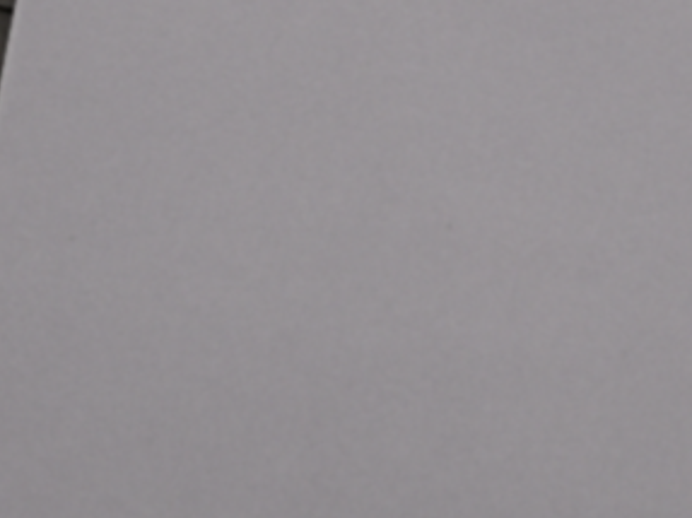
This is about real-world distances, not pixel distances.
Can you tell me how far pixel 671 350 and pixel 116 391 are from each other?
122 mm

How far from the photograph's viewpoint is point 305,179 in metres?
0.37

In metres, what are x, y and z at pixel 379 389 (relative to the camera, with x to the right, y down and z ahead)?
(0.007, 0.028, 0.346)

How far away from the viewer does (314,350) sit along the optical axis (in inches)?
13.83

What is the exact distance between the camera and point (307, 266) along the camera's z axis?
1.187 ft

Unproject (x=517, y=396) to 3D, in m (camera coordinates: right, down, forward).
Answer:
(0.037, 0.030, 0.345)

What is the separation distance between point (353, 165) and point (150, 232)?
0.05 meters

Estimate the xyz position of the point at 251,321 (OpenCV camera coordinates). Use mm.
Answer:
(-21, 14, 355)

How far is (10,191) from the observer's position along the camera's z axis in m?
0.37

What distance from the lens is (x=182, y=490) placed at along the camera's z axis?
1.102 ft

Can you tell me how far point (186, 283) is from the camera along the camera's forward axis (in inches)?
14.18

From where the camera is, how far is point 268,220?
0.37 meters

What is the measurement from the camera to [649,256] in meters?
0.36

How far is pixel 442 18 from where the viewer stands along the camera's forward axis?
39.6 centimetres
